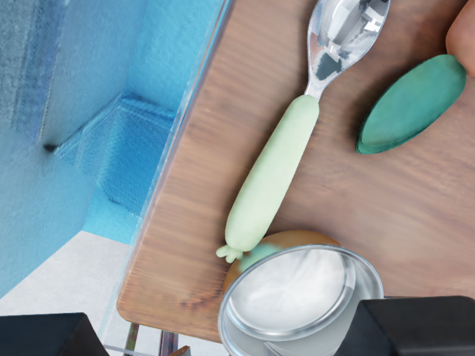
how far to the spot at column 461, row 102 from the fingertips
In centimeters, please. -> 18.0 centimeters.
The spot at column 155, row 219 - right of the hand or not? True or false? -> False.
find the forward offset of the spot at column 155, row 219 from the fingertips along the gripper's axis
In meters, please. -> 0.050 meters.
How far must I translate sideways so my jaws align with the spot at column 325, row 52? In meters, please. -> Right: 0.048 meters.
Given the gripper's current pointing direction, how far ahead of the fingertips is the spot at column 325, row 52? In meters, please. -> 0.055 meters.
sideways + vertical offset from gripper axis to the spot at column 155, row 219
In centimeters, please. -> Left: 3.9 centimeters, up: 4.9 centimeters.
